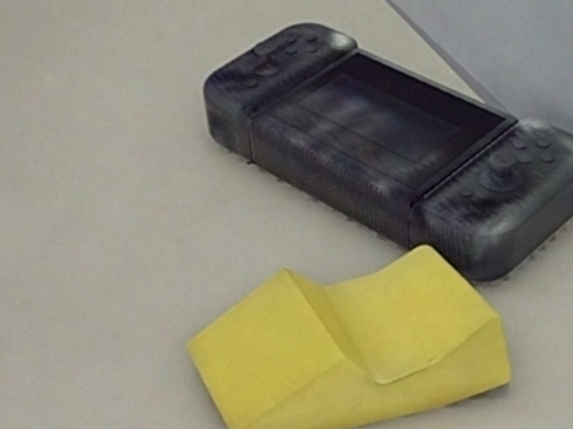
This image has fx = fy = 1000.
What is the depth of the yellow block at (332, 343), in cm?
41.8
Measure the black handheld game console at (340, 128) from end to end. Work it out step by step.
True span ≈ 20.8 cm
Endpoints: (212, 71), (562, 226)
Apparent span = √((562 − 212)² + (226 − 71)²) = 383 px
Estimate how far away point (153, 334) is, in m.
0.471
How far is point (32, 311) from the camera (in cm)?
48.6
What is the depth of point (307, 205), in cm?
52.5
